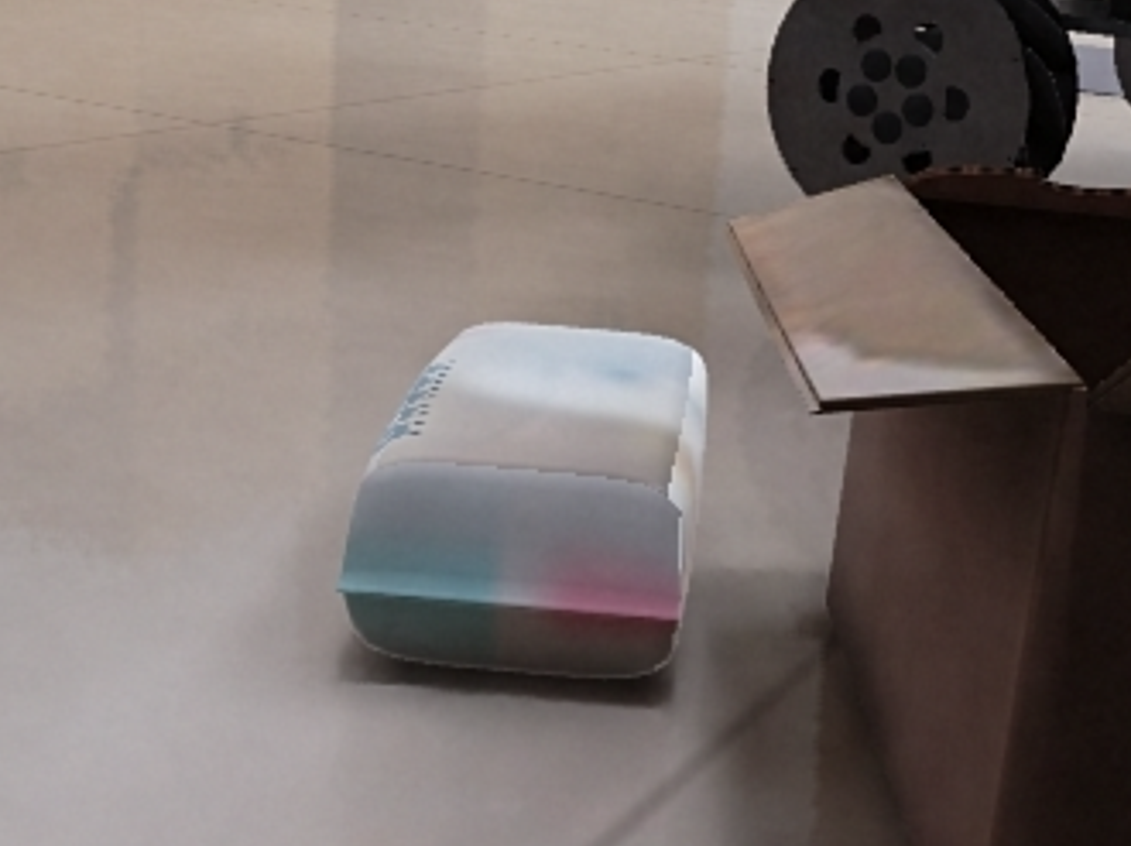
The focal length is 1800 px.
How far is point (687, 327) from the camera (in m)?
0.935
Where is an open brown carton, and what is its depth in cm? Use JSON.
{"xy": [1122, 744], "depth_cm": 38.1}
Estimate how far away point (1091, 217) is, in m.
0.573
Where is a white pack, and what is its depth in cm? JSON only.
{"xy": [591, 470], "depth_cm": 51.8}
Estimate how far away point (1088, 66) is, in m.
2.402
